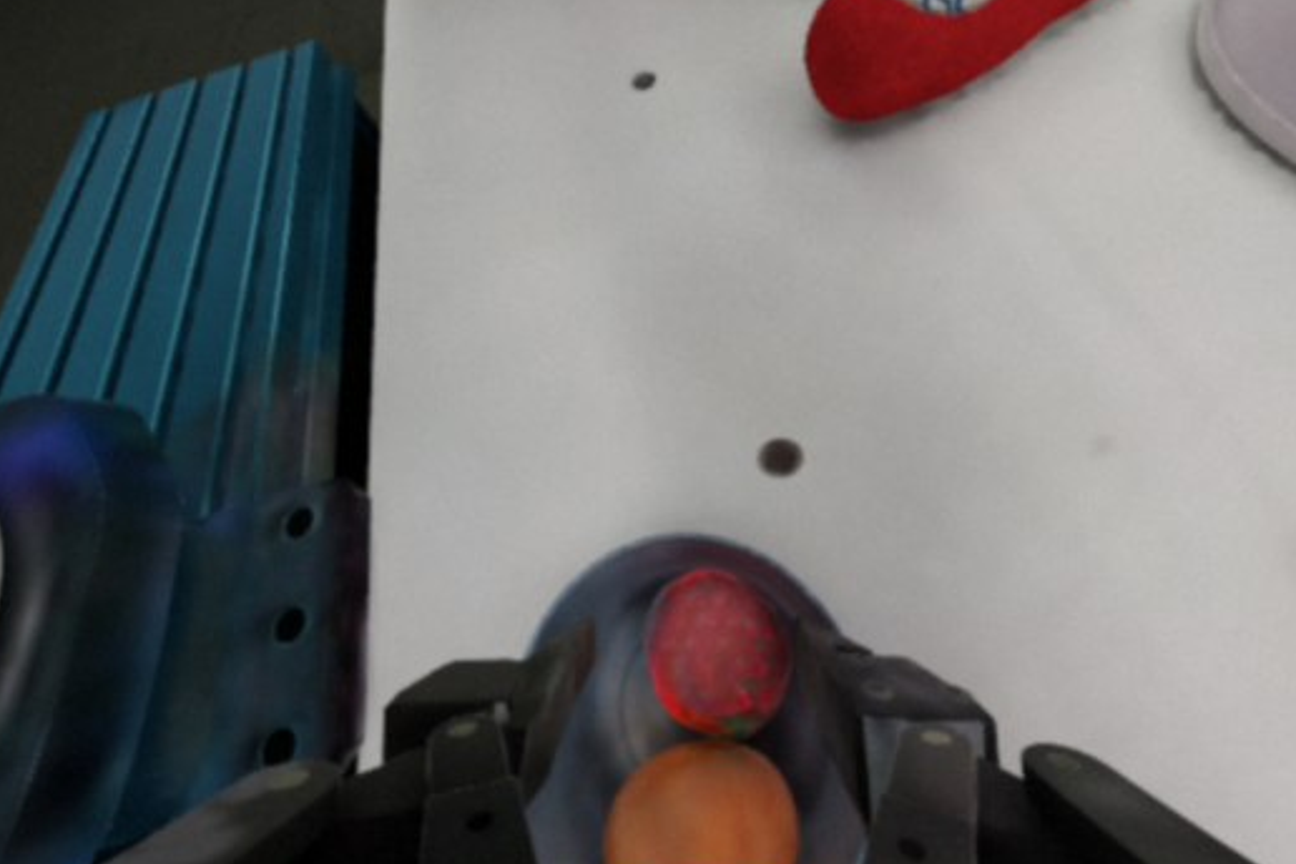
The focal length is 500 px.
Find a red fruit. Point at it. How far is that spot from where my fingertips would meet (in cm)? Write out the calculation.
Where the fingertips would meet: pixel (694, 636), depth ≈ 16.4 cm
Red fruit: pixel (742, 644), depth ≈ 16.2 cm
Forward = object depth − fingertip depth = 16.2 − 16.4 = -0.2 cm
Right of the fingertips ≈ 1.6 cm
Down from the fingertips ≈ 0.2 cm
Distance = √(forward² + right² + down²) = √((-0.2)² + 1.6² + 0.2²) = 1.6 cm
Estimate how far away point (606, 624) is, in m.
0.21
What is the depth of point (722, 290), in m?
0.28
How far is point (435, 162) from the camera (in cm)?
36.5
